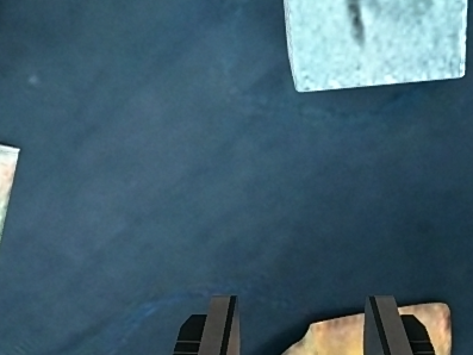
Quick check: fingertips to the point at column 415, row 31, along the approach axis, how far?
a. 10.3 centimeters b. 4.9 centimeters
a.
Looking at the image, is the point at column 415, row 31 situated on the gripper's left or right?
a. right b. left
a.
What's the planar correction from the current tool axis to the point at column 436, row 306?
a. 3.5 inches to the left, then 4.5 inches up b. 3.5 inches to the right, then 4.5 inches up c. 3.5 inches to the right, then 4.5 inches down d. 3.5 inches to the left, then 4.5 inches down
c.
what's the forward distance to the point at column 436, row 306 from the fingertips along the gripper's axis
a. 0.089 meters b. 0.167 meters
b.
